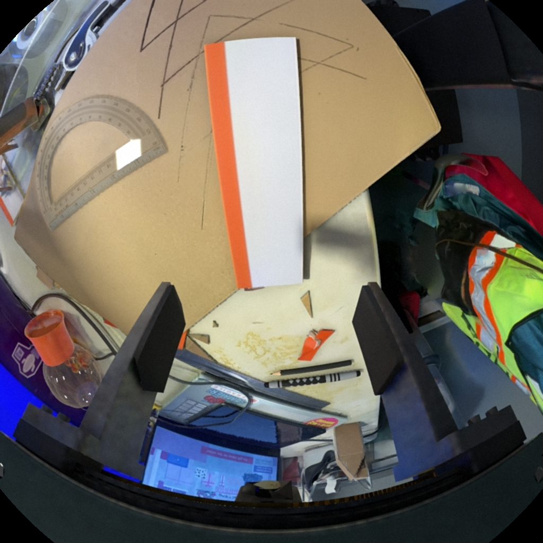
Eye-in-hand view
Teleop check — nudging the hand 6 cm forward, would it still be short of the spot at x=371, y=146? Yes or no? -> yes
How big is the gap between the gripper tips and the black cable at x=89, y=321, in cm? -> 26.5 cm from the fingertips.
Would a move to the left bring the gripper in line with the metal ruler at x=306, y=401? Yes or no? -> no
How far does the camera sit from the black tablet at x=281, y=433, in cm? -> The black tablet at x=281, y=433 sits about 40.7 cm away.
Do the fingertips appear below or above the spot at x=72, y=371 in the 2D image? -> In the 2D image, the fingertips are above the spot at x=72, y=371.
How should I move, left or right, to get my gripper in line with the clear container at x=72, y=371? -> Left, judging by the image.
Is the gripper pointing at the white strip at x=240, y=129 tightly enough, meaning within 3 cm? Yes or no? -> no
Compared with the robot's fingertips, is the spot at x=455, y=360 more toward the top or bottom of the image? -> The spot at x=455, y=360 is closer to the bottom edge than the robot's fingertips.
